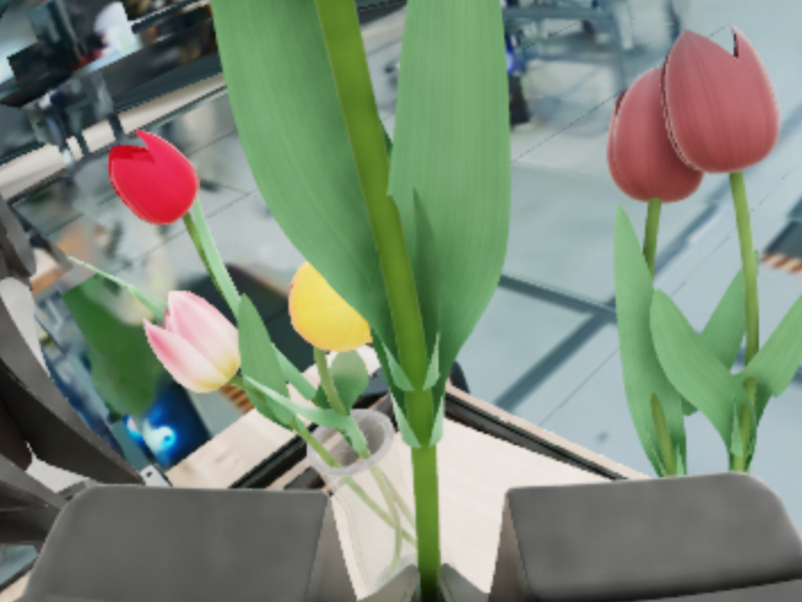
Robot, how far forward along the approach axis is the dark red tulip flower at pixel 737,87 from your fingertips? A rough figure will do.
=> 10 cm
Is the pink tulip flower at pixel 205,348 left or right of the gripper, and by how much? A rough figure will do.
=> left 9 cm
Find the offset of the orange yellow tulip flower at pixel 310,305 from the fingertip point, expressed in the gripper frame. A rough figure will do.
=> left 3 cm, up 2 cm, forward 9 cm
How far left or right should I steer the arm to line up with the red tulip flower at pixel 160,171? A rough figure will do.
=> left 12 cm
Is the gripper going to be short of the pink tulip flower at pixel 205,348 even after moving 30 cm in the direction it points? Reply YES or NO.
=> NO
